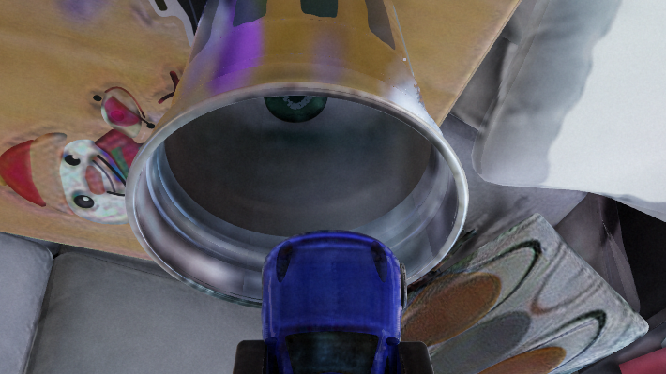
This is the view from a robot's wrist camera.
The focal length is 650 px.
The point at 58,138 has a depth from the camera of three hundred twenty-four millimetres.
From the lens, the patterned cushion near 525,283 is about one thousand one hundred twenty-seven millimetres away.
The picture puts the point at 353,4 at a depth of one hundred ninety-nine millimetres.
Looking through the camera, the point at 490,364 is about one thousand one hundred ninety-one millimetres away.
Of the two, the point at 354,267 and the point at 252,159, the one nearest the camera is the point at 354,267.
Straight-line distance, the point at 58,138 to the patterned cushion near 525,283: nine hundred forty-eight millimetres.
Between the point at 565,354 and the point at 215,22, the one more in the foreground is the point at 215,22.
